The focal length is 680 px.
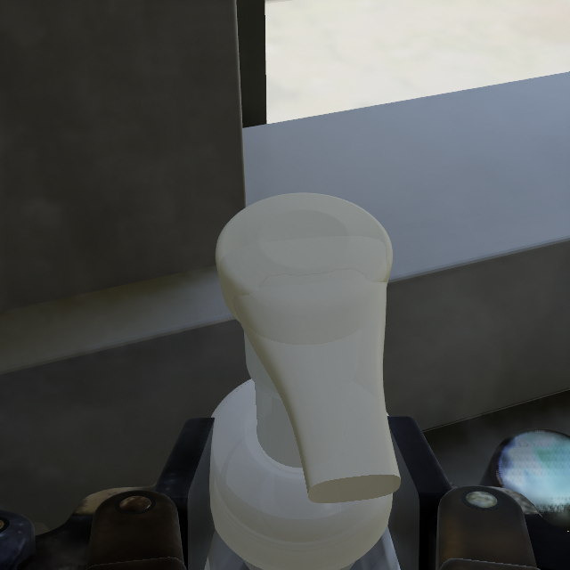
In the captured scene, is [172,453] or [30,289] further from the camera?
[30,289]

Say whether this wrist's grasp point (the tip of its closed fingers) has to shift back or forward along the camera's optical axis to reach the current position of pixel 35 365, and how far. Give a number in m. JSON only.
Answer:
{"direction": "forward", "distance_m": 0.052}

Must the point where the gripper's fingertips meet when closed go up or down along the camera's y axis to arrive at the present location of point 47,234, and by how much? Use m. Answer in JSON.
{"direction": "up", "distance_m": 0.051}

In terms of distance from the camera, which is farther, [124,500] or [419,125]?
[419,125]

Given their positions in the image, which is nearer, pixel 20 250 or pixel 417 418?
pixel 20 250

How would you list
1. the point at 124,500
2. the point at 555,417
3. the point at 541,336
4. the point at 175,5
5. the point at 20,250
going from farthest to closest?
the point at 555,417
the point at 541,336
the point at 20,250
the point at 175,5
the point at 124,500

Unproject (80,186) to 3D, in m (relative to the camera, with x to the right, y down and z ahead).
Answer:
(-0.056, -0.027, 0.187)

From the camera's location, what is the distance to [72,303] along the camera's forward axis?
0.695ft

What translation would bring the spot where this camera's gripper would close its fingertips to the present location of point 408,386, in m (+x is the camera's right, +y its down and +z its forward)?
(0.045, 0.003, 0.125)

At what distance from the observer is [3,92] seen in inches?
6.40

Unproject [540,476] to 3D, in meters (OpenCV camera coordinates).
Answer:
(0.082, 0.061, 0.218)

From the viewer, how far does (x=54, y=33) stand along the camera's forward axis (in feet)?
0.51

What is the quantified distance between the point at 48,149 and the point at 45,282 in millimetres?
47

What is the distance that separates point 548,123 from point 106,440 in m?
0.21

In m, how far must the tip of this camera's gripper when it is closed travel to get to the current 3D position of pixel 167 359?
0.08

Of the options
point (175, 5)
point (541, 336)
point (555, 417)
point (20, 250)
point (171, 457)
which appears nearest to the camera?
point (171, 457)

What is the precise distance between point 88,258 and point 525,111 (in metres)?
0.19

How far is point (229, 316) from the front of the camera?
0.684ft

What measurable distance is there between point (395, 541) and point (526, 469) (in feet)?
0.36

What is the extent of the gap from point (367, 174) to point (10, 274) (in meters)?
0.13

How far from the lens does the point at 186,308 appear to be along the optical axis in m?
0.21

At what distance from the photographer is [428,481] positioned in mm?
110

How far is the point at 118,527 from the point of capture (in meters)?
0.09

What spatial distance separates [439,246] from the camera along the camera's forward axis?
0.23 meters

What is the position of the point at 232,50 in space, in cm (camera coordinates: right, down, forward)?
(-1.3, -5.9, 17.3)

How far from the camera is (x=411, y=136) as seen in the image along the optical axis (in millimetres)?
276

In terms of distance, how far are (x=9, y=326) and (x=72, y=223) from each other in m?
0.04
